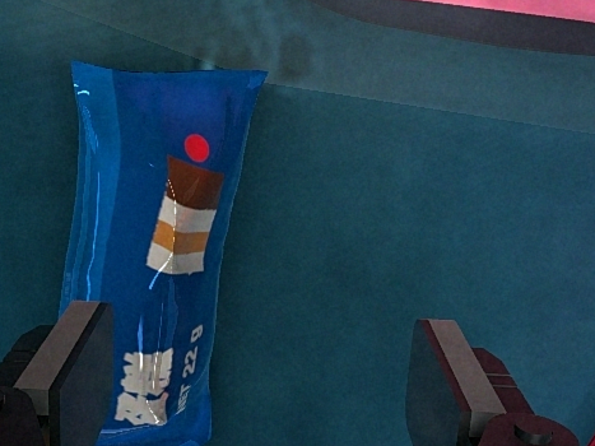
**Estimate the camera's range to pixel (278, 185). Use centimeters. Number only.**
23.8

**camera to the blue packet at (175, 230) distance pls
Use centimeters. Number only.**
18.9

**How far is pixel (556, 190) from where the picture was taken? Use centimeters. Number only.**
23.9

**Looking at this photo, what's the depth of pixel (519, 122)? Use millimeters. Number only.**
234

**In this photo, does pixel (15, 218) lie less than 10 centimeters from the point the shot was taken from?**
no

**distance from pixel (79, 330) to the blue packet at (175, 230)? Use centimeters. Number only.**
5.8

